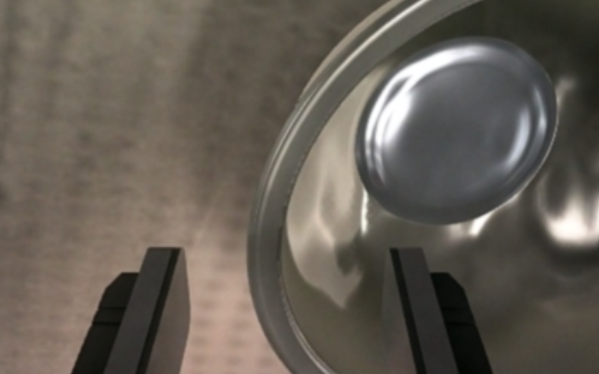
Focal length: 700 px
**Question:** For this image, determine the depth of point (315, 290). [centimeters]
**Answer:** 19.8 cm

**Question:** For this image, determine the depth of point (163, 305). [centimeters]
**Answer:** 12.5 cm

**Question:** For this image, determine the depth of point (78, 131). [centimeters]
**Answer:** 19.0 cm

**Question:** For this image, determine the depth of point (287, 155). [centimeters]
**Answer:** 14.2 cm

